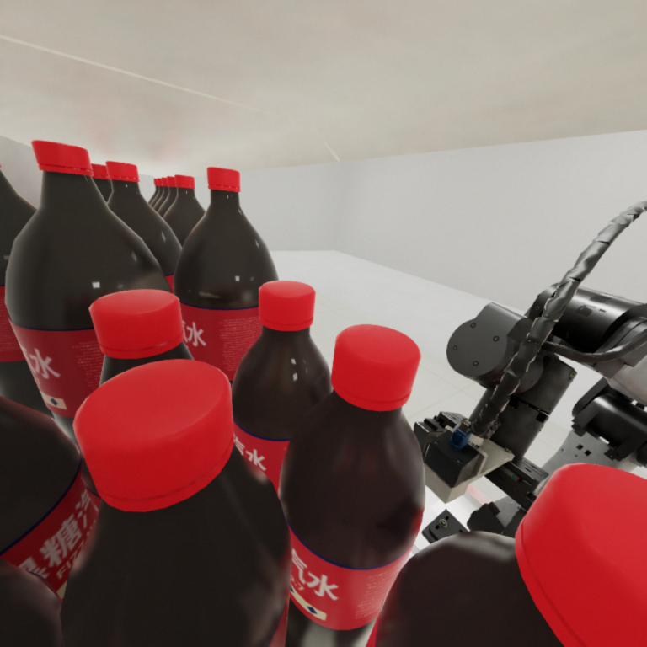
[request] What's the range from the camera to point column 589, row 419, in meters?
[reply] 0.382 meters
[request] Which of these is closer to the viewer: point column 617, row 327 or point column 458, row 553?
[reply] Point column 458, row 553
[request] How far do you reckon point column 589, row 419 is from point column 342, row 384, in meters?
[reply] 0.497 meters
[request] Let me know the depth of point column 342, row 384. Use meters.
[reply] 0.085 meters
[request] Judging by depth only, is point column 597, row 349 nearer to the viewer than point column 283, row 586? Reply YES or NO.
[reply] NO
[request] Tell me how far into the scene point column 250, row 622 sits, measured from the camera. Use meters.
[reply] 0.065 meters
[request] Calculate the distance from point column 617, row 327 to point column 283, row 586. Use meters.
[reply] 0.306 meters
